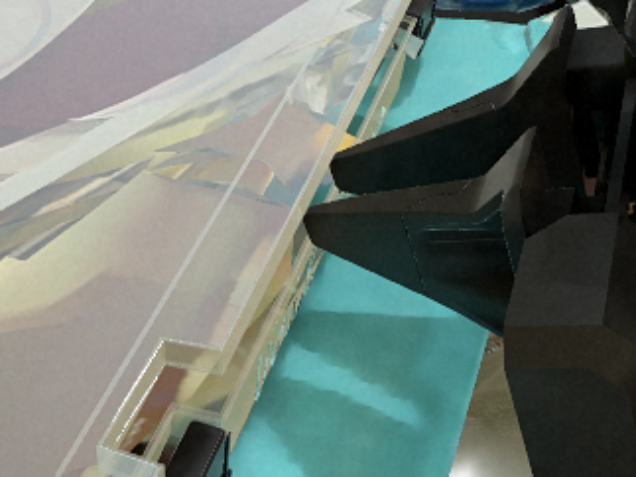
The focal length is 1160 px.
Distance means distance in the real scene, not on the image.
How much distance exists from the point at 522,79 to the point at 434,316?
3.12 inches

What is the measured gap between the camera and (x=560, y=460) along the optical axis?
0.23 metres

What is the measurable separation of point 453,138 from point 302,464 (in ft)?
0.31

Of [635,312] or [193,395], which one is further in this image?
[193,395]

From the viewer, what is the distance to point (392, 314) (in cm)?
34.5

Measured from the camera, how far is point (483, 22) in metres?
0.46

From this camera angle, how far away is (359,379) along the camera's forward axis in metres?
0.33

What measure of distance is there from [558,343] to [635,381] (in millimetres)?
15

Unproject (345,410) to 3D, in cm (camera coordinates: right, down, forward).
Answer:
(0.8, 4.7, 31.8)

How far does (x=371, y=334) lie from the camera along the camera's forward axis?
33.9 cm

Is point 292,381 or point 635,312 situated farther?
point 292,381

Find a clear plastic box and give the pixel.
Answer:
(95, 85)

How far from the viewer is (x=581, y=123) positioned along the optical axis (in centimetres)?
31.0

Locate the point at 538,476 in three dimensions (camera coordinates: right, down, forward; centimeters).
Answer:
(4.3, 4.7, 22.9)

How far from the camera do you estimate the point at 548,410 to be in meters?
0.22

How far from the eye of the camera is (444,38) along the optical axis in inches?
18.03

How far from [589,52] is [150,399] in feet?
0.47

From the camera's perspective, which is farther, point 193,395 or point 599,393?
point 193,395
